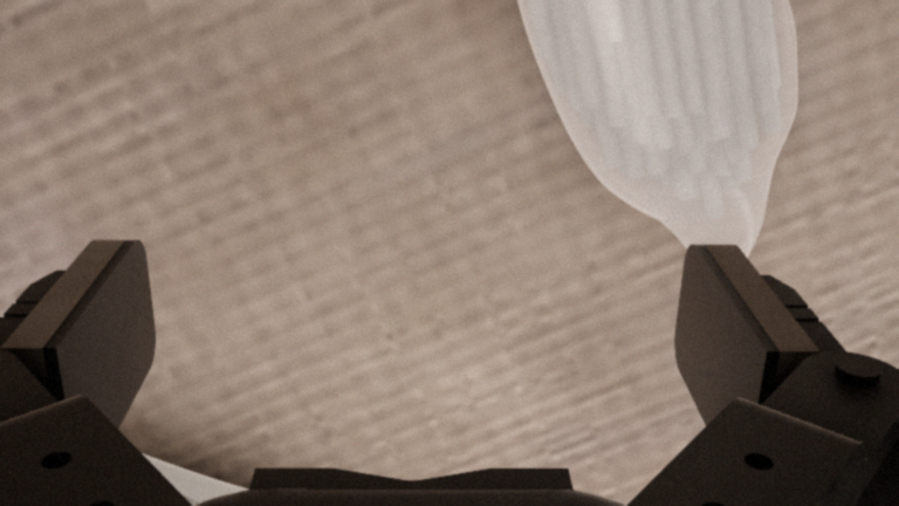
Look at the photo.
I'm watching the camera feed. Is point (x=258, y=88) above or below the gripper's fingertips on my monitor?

above

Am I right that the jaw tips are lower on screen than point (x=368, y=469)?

no

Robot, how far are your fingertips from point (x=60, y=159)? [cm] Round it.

19

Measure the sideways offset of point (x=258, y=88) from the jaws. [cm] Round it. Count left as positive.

5

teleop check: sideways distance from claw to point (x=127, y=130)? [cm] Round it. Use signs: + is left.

9

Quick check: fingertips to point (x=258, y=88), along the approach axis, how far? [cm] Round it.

15

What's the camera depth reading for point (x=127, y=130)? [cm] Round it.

30

